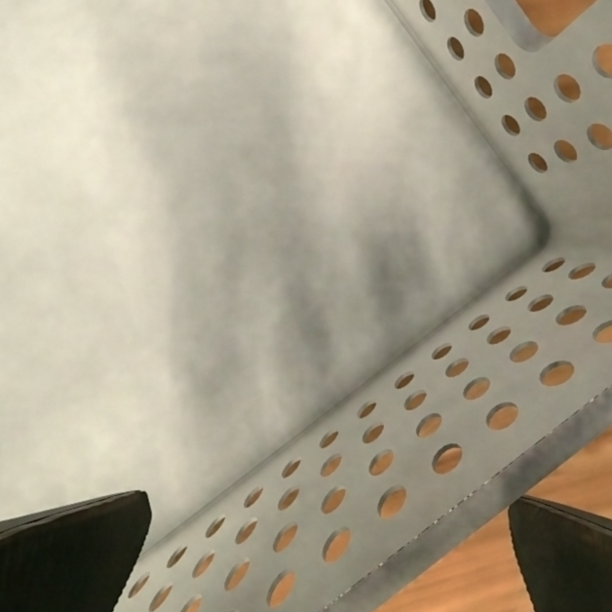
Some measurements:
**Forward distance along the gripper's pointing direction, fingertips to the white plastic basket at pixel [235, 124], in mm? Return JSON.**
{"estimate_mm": 81}

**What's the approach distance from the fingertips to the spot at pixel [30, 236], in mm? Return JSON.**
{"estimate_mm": 64}

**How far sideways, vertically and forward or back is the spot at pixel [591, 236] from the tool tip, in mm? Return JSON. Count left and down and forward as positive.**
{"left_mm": -78, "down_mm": -46, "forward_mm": 50}

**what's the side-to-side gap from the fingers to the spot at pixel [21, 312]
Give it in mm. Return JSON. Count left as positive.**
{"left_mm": 108}

